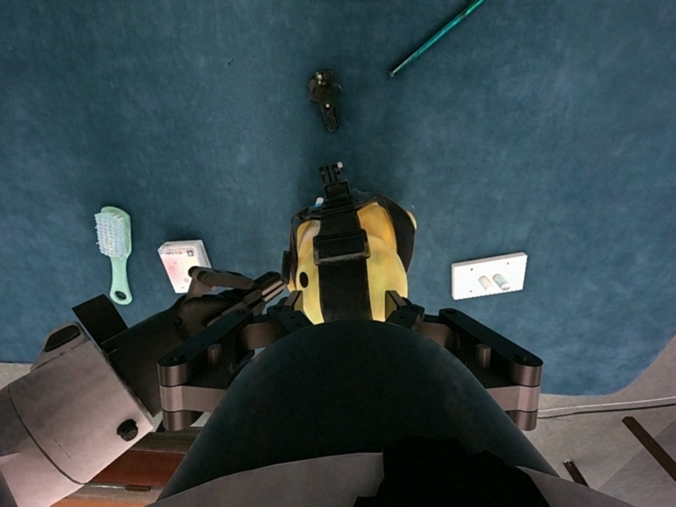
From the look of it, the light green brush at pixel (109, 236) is 363 mm from the camera.
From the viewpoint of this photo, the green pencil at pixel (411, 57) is 276 mm away.
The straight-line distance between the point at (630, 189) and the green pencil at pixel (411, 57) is 325 mm.
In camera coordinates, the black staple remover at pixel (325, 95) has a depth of 271 mm.
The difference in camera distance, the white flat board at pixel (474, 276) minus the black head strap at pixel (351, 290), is 214 mm.
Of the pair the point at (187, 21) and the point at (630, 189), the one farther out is the point at (630, 189).
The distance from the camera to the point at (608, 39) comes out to 274 mm.
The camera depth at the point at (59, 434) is 169 mm.
